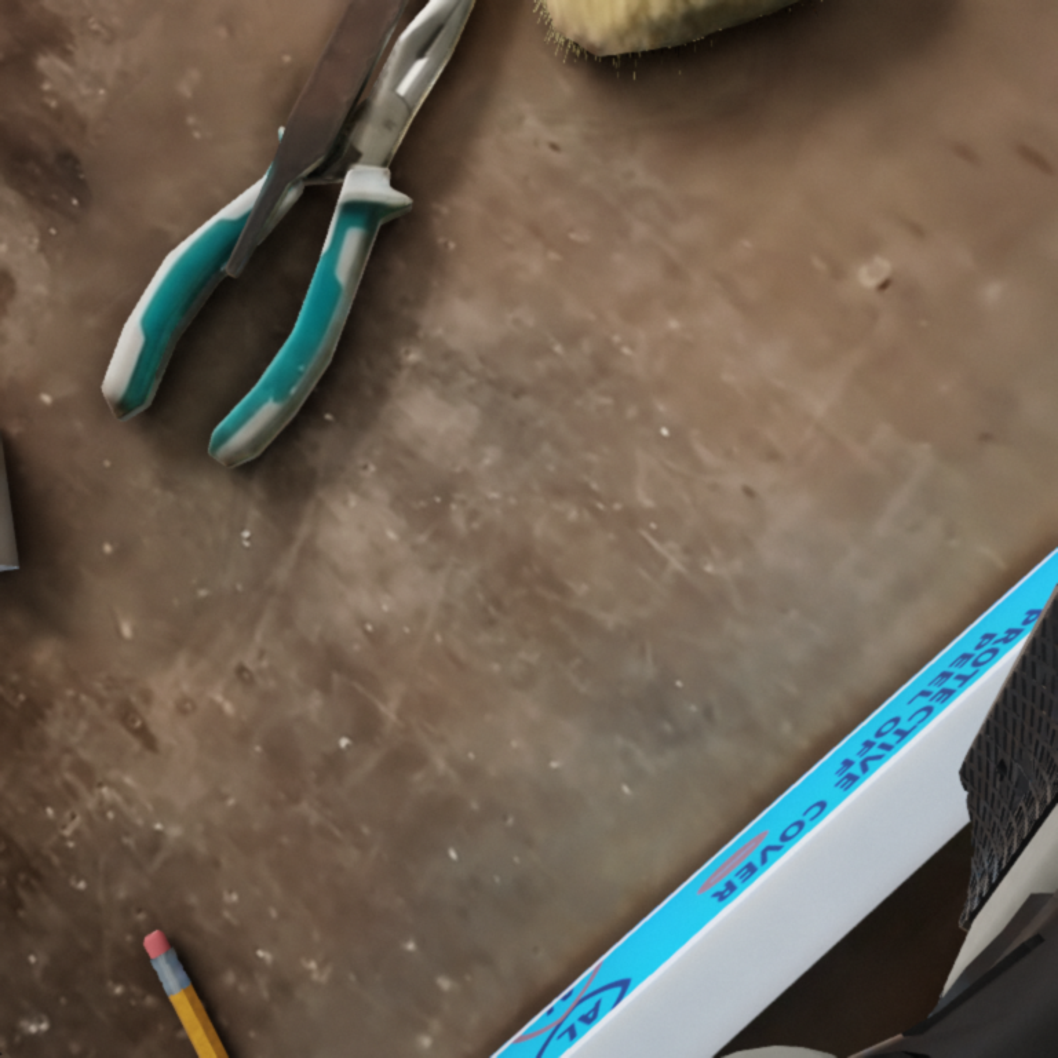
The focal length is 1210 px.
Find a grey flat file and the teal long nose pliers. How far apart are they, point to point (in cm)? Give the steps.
Grey flat file: at (338, 68), depth: about 37.6 cm
Teal long nose pliers: at (358, 152), depth: about 37.8 cm
Difference in the image plane: about 2.6 cm
Depth difference = 37.8 - 37.6 = 0.2 cm
Total distance = sqrt(difference in the image plane^2 + depth difference^2) = sqrt(2.6^2 + 0.2^2) = 2.6 cm
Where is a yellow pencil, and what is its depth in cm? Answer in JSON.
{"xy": [159, 958], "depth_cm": 36.6}
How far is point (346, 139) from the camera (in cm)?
37.8
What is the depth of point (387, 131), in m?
0.38
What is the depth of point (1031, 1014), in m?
0.07
